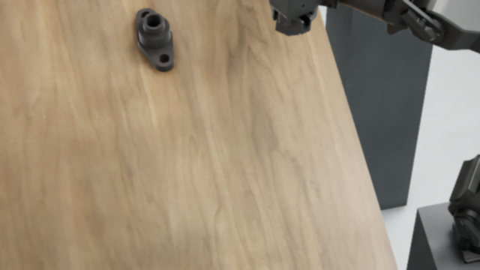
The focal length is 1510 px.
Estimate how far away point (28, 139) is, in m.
2.04
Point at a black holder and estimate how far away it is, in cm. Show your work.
Position in the image: (154, 40)
Edge pixels: (138, 41), (172, 38)
Span in the image = √((172 - 138)² + (41 - 38)²) = 34 px
Real span ≈ 4.8 cm
Distance from the camera = focal length · real span / span in the image = 1510 · 4.8 / 34 = 213.2 cm
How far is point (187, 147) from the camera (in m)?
2.04
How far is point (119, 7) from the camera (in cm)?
216.6
